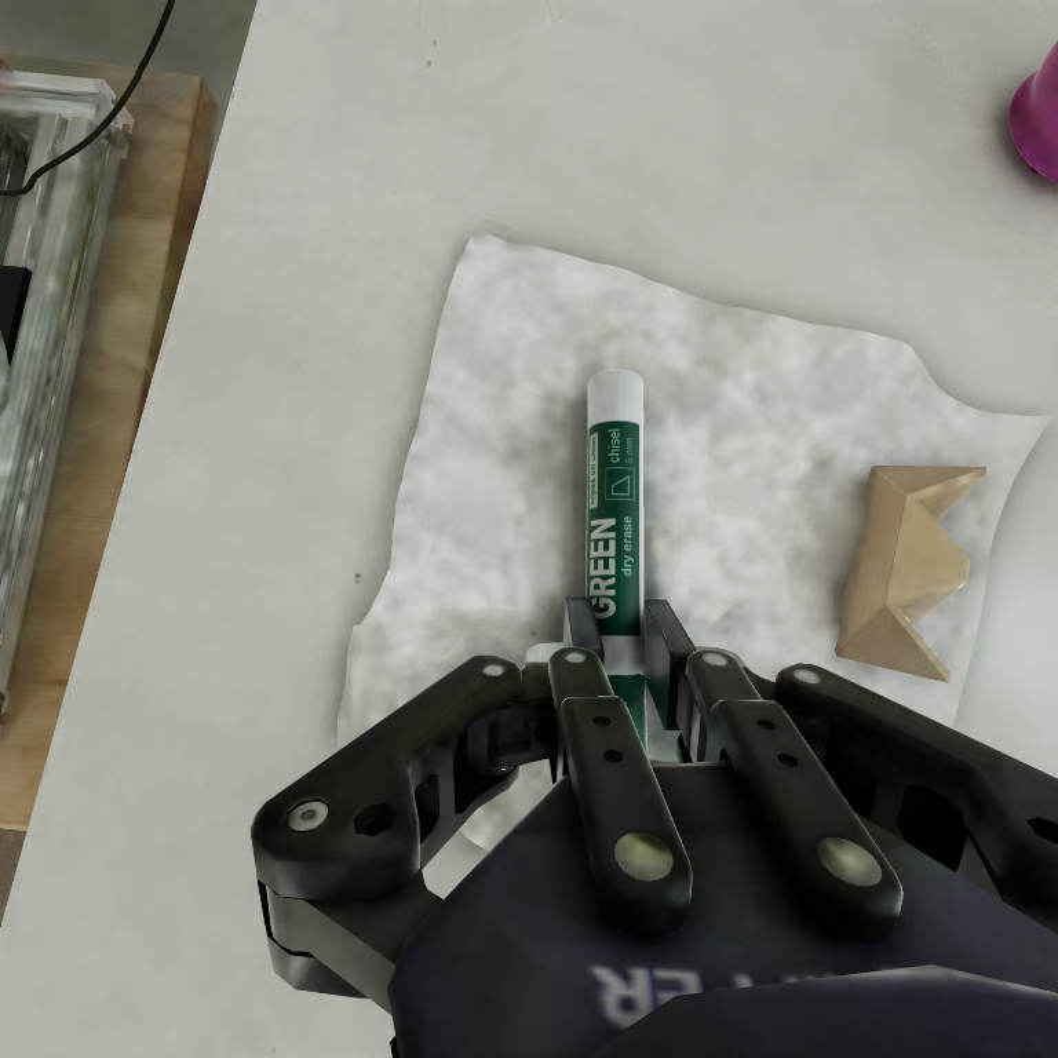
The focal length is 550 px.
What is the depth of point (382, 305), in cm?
19.4
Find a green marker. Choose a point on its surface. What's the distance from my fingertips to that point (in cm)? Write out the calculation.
Where the fingertips would meet: at (611, 630), depth ≈ 17.0 cm
Green marker: at (621, 493), depth ≈ 16.2 cm
Ahead = object depth − fingertip depth = 16.2 − 17.0 = -0.8 cm
Right of the fingertips ≈ 0.2 cm
Down from the fingertips ≈ -4.2 cm
Distance = √(ahead² + right² + down²) = √((-0.8)² + 0.2² + (-4.2)²) = 4.3 cm
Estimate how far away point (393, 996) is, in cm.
6.2
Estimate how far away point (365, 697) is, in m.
0.160
